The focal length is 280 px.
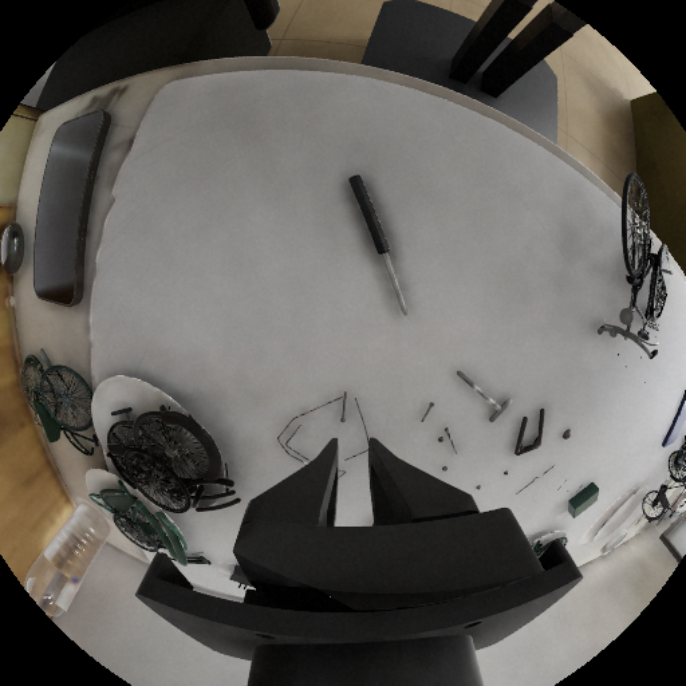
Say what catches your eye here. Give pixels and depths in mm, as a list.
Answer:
- black model bicycle [614, 330]: 126 mm
- black wheel [156, 484]: 159 mm
- clear water bottle [89, 525]: 199 mm

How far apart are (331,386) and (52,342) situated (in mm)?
260

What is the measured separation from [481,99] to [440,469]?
851mm

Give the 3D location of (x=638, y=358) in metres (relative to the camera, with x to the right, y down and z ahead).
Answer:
(0.292, 0.015, 0.161)

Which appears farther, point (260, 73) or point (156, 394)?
point (156, 394)

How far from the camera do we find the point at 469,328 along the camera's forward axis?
15.2 cm

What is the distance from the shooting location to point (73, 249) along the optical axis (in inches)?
4.80

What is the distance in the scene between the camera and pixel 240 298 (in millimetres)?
146

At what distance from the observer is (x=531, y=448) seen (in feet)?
0.579

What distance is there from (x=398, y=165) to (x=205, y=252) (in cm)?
11.6

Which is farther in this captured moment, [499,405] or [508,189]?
[499,405]

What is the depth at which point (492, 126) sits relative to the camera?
0.113 meters

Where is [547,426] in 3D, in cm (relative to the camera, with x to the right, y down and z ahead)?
(16.8, 6.9, 17.8)

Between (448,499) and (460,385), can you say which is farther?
(460,385)

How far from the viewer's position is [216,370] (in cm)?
15.9

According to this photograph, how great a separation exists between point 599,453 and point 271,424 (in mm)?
340

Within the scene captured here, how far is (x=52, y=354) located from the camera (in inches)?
6.19

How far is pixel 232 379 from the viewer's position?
16.1 cm
